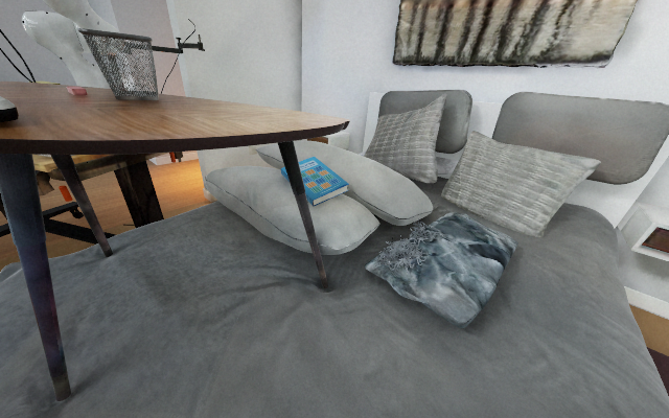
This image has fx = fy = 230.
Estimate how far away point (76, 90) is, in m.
0.458
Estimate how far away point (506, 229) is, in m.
1.107
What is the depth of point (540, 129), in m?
1.234
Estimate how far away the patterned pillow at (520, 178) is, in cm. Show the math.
Physical size ≈ 42.9 cm
Edge pixels: (509, 228), (528, 147)
Apparent size = √((528 − 509)² + (228 − 147)²) = 83 px
Distance = focal length × physical size / apparent size = 230 × 42.9 / 83 = 118.9 cm
